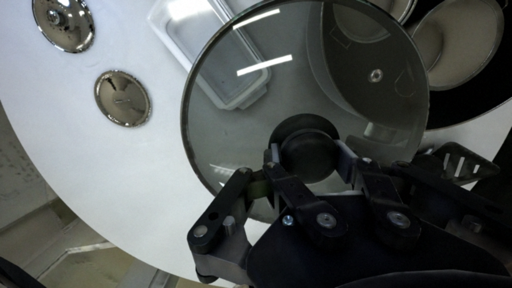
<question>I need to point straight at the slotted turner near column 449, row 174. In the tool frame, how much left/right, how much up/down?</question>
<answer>283 mm to the right / 100 mm down</answer>
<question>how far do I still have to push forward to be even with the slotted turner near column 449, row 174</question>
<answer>124 mm</answer>
